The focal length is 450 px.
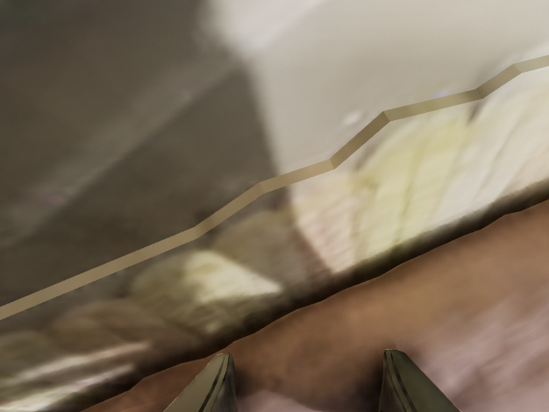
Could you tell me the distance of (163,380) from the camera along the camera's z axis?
103 mm

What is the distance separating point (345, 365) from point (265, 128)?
0.059 meters

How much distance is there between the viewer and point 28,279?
0.209ft

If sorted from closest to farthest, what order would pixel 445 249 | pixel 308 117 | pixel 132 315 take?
1. pixel 308 117
2. pixel 132 315
3. pixel 445 249

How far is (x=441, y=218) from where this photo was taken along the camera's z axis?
0.326 feet

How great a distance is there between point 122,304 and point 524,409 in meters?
0.086

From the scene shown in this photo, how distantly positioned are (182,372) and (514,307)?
76mm

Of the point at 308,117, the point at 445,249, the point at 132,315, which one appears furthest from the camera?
the point at 445,249

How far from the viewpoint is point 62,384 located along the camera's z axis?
96 millimetres

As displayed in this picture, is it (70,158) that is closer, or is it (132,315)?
(70,158)

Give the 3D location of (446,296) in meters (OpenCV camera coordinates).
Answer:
(0.038, 0.020, 0.095)

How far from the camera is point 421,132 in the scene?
6.6 centimetres

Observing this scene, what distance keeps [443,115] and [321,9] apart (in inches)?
1.12

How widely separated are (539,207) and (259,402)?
0.272ft

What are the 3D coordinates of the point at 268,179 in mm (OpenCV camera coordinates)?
(-1, -4, 65)

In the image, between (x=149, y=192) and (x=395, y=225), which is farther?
(x=395, y=225)

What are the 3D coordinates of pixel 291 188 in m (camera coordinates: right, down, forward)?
(0.003, -0.002, 0.065)

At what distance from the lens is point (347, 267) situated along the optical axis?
0.338 feet

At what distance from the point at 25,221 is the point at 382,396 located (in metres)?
0.067

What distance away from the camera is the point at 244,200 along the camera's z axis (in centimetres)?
6.5

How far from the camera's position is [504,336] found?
9.1cm

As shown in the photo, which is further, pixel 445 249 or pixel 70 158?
pixel 445 249

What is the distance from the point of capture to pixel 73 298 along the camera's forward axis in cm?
6.8
